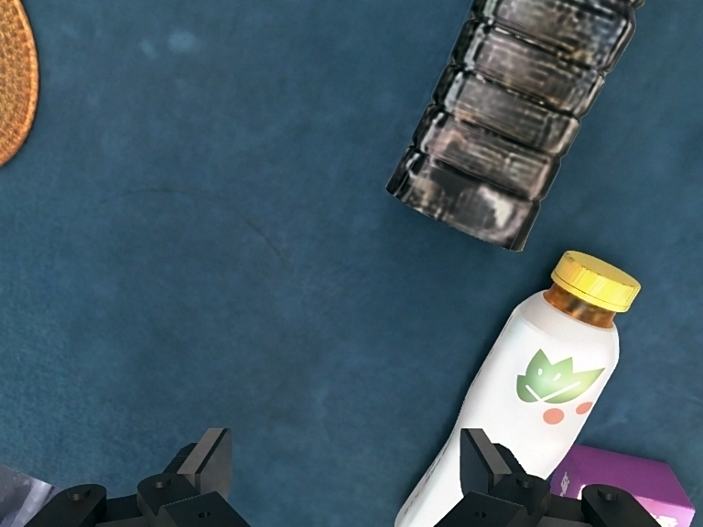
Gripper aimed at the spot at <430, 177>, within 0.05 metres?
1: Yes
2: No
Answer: 2
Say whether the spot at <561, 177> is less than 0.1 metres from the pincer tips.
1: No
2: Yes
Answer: 1
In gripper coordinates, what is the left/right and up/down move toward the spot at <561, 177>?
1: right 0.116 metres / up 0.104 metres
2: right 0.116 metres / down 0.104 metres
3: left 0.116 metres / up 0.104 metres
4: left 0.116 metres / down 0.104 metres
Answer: 1
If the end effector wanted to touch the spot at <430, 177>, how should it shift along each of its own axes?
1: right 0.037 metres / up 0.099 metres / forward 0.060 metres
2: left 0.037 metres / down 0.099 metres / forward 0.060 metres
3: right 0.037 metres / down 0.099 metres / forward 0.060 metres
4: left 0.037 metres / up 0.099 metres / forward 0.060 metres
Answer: 1
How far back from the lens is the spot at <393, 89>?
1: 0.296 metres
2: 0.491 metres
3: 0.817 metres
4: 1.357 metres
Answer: 1
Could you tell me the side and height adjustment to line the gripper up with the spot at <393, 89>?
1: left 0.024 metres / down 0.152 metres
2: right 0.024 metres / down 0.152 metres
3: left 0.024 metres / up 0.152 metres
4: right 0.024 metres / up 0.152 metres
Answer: 4
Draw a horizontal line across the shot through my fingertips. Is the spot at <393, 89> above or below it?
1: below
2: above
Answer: 2
